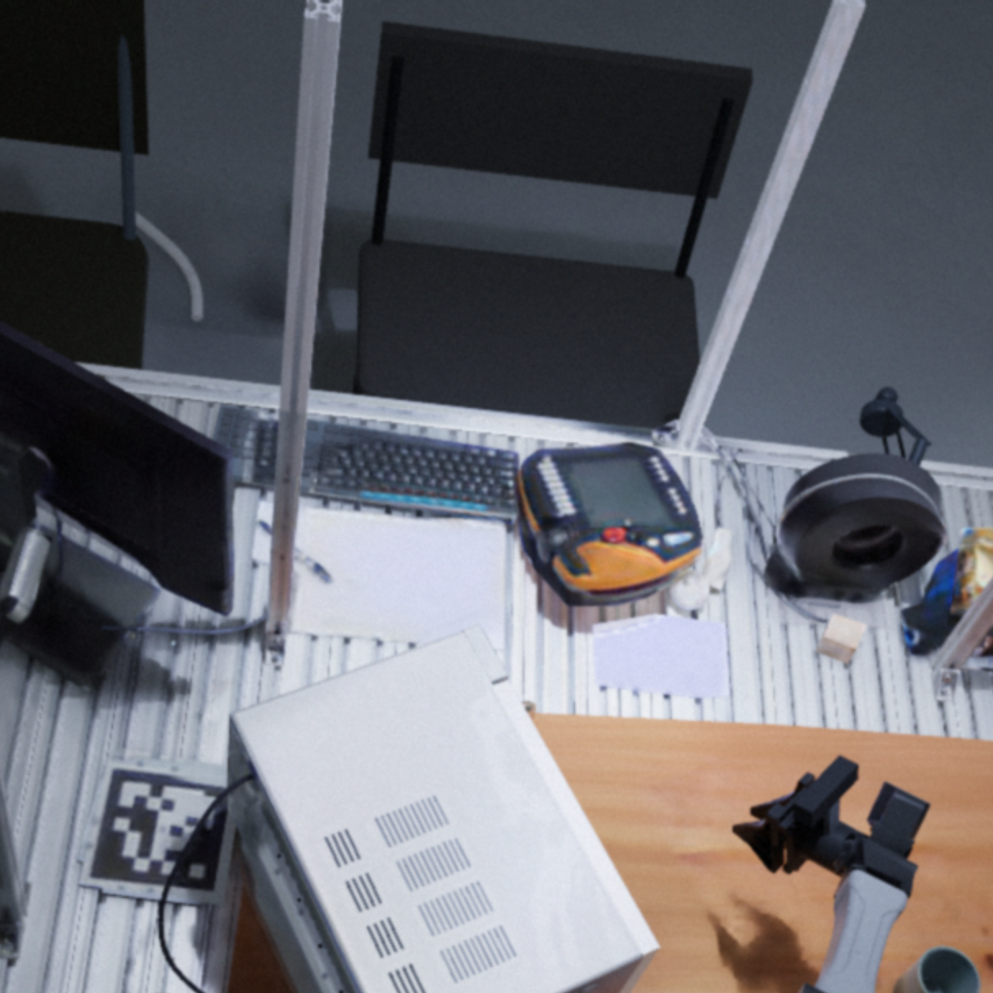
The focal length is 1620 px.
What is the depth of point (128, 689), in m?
2.118
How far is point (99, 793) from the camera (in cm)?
202.6
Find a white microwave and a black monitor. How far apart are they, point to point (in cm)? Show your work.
White microwave: at (526, 923), depth: about 174.6 cm
Black monitor: at (158, 476), depth: about 182.0 cm
Gap across the image: about 64.2 cm
Depth gap = 182.0 - 174.6 = 7.4 cm
Distance = sqrt(gap across the image^2 + depth gap^2) = sqrt(64.2^2 + 7.4^2) = 64.6 cm
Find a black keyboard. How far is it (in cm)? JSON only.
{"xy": [374, 451], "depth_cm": 236.1}
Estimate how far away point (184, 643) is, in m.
2.167
